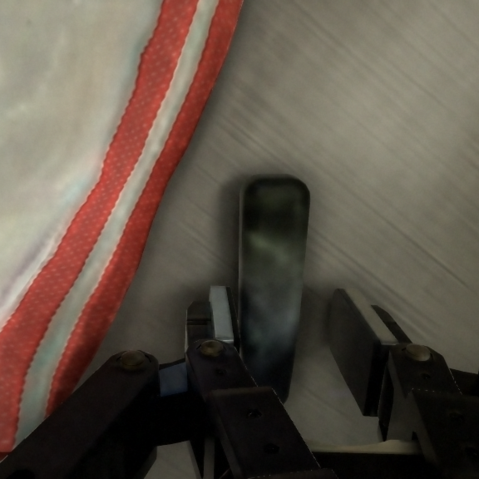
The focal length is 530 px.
Q: Tell me whether the jaws would still fall short of the point at (436, 104) once pushed 2 cm along their axis. (Y/N)
A: N
Q: Straight-line distance, gripper fingertips to the point at (386, 142)? Give it in centimeters.
A: 6.2 cm
Q: Are the gripper and the point at (436, 104) aligned to within 3.5 cm? (Y/N)
A: N
Q: Along the gripper's forward direction, how far do the fingertips have left to the point at (452, 222)? Give it in centimeters.
A: 0.6 cm
